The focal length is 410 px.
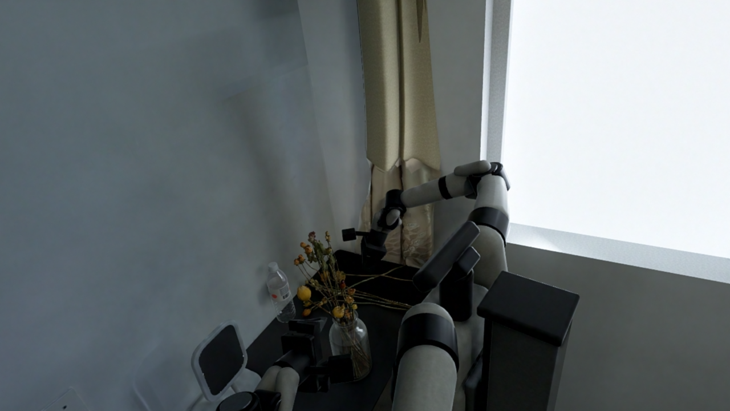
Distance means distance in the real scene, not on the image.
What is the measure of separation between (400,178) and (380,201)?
98 mm

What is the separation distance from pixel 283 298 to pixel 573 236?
93.3 cm

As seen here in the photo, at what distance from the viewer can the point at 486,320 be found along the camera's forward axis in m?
0.665

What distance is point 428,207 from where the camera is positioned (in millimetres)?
1320

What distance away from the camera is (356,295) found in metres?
1.414

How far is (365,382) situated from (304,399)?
16.6 cm

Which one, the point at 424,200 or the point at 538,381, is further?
the point at 424,200

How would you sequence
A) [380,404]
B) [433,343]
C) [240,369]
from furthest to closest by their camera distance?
[380,404] > [240,369] > [433,343]

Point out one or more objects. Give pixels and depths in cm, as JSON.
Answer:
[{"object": "clear water bottle", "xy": [280, 288], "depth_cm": 126.6}, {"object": "leafy dried flower stem", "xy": [319, 250], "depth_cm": 101.7}]

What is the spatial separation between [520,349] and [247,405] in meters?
0.417

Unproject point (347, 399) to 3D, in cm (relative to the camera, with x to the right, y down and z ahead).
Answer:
(-4.7, 50.8, 107.6)

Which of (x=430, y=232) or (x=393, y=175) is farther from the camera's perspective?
(x=430, y=232)

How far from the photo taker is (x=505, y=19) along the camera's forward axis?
1071 millimetres

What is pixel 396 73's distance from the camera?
1.124 m

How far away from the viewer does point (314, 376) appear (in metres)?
0.736

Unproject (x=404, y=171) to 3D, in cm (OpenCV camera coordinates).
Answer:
(12.1, -10.4, 125.5)

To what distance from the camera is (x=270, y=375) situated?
686 millimetres

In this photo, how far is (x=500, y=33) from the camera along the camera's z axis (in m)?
1.093
